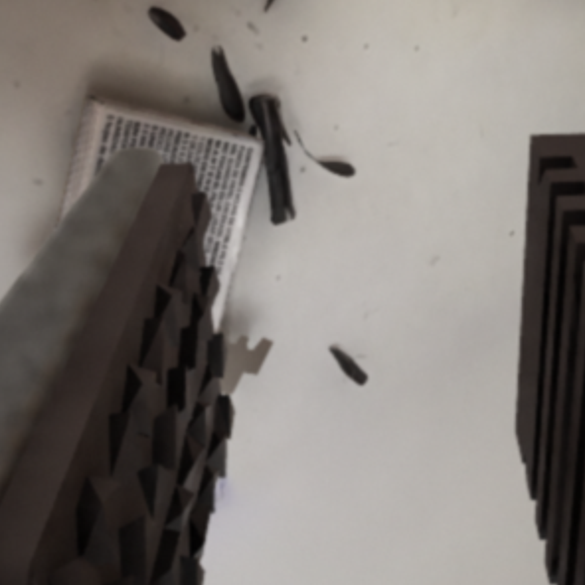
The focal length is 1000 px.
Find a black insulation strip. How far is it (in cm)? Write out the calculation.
Pixel: (271, 135)
Edge pixels: (259, 94), (290, 221)
Apparent size = √((290 - 259)² + (221 - 94)²) = 131 px
Real size ≈ 2.2 cm
Depth = focal length × real size / apparent size = 1000 × 2.2 / 131 = 16.8 cm
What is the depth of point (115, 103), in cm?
14.2
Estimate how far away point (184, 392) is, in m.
0.06
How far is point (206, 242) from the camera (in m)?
0.15
